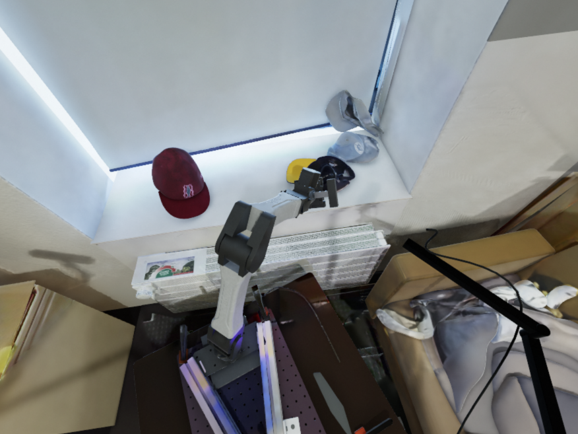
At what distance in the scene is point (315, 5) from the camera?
812mm

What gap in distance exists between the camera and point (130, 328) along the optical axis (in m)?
1.480

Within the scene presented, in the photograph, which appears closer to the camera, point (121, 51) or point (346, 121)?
point (121, 51)

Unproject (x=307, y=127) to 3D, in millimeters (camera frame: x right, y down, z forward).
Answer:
(85, -429, 1208)

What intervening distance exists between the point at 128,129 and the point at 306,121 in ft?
2.469

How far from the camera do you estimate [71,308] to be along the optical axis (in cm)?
108.0

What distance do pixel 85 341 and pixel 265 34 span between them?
147.2 centimetres

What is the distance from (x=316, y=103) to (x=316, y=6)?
1.172 ft

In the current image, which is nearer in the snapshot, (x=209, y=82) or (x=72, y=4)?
(x=72, y=4)

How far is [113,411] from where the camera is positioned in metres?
1.274

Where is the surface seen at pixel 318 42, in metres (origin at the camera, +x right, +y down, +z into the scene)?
(0.104, -0.634, 0.909)

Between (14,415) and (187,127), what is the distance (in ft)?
3.703

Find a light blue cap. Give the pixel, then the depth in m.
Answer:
[366,147], 1.143 m

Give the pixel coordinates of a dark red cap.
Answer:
(177, 194)

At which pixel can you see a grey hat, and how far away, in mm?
(338,111), 1147 mm

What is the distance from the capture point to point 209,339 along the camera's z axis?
0.643 metres

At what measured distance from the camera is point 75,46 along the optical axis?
2.387 feet

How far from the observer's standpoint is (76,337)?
1.093 metres

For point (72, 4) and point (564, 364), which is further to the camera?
point (564, 364)

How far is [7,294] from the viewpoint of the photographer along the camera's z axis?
0.884 m
